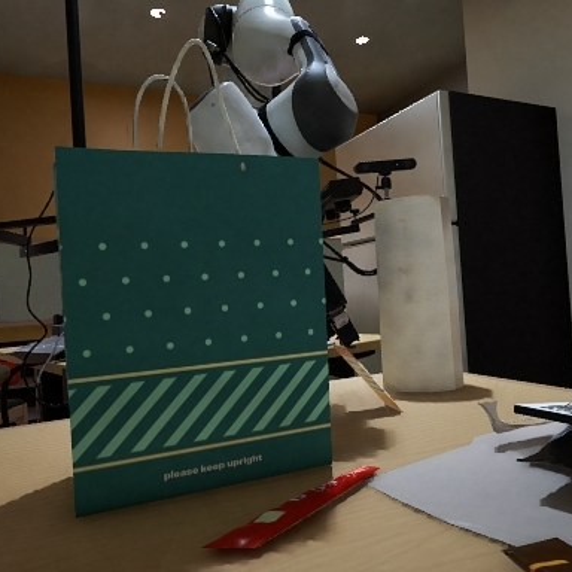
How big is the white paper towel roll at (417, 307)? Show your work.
Real span ~ 28.1 cm
Edge pixels: (410, 196), (424, 391)
Apparent span = sqrt((424 - 410)**2 + (391 - 196)**2) = 196 px
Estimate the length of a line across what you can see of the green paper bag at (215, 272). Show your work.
Real span ~ 20.9 cm
Edge pixels: (59, 283), (323, 265)
Apparent span = sqrt((323 - 59)**2 + (283 - 265)**2) = 265 px
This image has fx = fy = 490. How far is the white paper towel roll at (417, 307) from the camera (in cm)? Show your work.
Depth = focal length * real span / apparent span = 490 * 28.1 / 196 = 70.2 cm
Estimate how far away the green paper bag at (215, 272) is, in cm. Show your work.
Depth = focal length * real span / apparent span = 490 * 20.9 / 265 = 38.6 cm
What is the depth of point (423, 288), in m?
0.71
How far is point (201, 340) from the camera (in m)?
0.39
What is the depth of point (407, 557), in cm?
27.4
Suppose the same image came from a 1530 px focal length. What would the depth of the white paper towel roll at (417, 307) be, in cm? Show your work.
Depth = focal length * real span / apparent span = 1530 * 28.1 / 196 = 219.4 cm
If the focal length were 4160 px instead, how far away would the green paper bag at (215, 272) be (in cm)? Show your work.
Depth = focal length * real span / apparent span = 4160 * 20.9 / 265 = 328.1 cm
